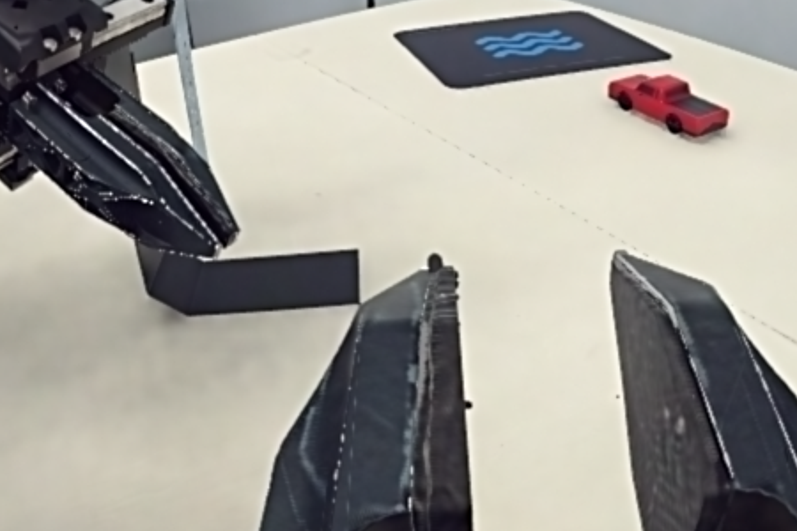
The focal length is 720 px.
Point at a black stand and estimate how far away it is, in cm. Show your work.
Location: (333, 275)
Endpoints: (141, 277), (359, 285)
Span in pixels = sqrt((359 - 141)^2 + (285 - 277)^2) = 218 px
True span ≈ 12.1 cm
Distance from the camera = focal length * true span / span in pixels = 720 * 12.1 / 218 = 40.0 cm
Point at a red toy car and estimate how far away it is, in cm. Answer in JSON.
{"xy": [695, 112], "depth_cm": 54.9}
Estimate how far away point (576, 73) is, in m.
0.698
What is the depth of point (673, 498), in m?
0.063
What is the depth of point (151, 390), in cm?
32.7
